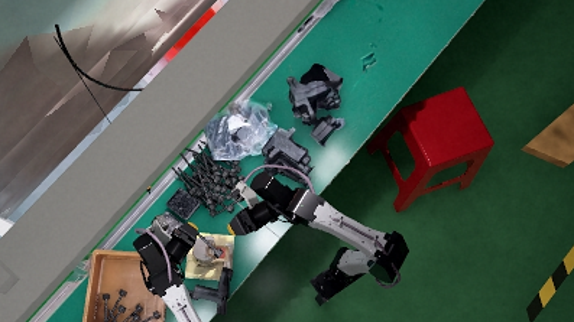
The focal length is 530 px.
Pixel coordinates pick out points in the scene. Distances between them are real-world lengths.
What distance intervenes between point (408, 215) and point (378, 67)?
0.85 m

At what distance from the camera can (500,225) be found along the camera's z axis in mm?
2502

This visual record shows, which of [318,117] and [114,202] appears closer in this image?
[114,202]

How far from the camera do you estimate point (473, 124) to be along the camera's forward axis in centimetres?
217.9

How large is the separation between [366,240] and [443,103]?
1.14m

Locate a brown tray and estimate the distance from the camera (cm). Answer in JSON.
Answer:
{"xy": [106, 277], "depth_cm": 162.2}

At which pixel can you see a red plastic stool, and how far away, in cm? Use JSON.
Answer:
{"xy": [443, 117], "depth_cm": 218.7}

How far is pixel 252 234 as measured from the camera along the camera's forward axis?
1.70 metres

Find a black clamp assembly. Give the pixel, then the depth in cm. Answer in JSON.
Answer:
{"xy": [221, 305], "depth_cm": 156.4}

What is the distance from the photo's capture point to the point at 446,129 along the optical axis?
85.40 inches

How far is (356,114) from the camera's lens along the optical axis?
1870mm

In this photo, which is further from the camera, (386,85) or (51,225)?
(386,85)

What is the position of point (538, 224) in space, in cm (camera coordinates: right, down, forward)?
(112.5, 29.6, 251.1)

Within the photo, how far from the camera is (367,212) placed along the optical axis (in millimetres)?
2502

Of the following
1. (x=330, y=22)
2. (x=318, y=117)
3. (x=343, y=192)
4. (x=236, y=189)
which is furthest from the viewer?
(x=343, y=192)

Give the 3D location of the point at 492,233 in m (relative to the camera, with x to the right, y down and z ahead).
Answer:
(0.920, 0.335, 2.488)

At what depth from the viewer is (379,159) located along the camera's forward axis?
8.540ft

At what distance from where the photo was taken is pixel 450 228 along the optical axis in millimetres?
2488

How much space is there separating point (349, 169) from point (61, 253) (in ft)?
6.40

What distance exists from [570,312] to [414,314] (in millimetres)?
656
